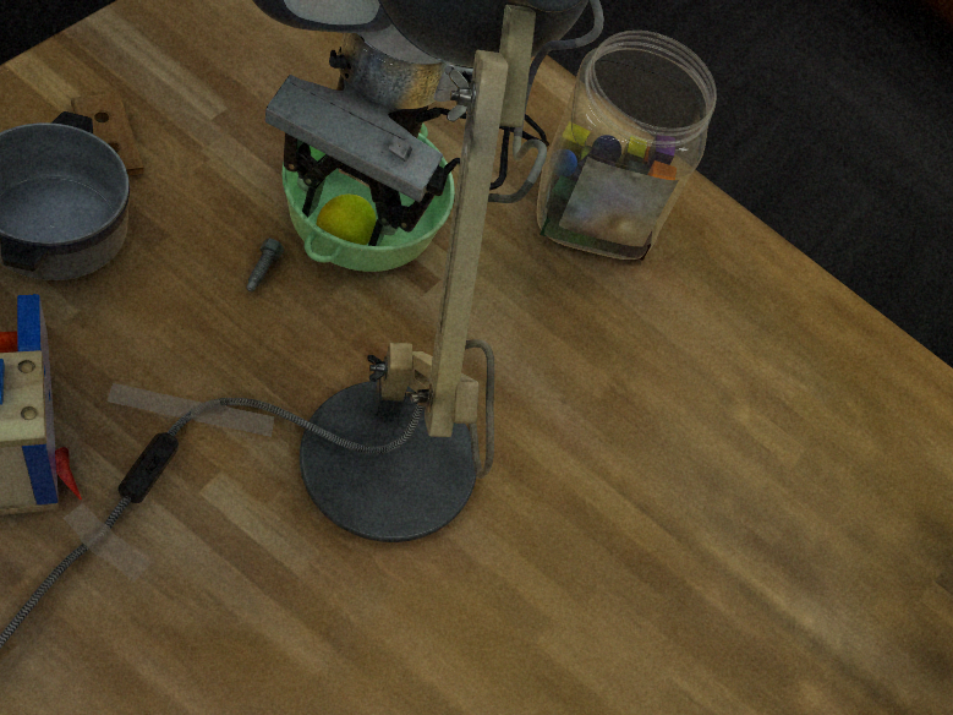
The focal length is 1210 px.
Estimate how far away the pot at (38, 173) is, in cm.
102.1
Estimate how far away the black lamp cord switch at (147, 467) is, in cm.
98.4
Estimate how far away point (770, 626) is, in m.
1.057
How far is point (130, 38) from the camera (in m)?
1.169
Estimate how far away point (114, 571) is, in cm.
92.2
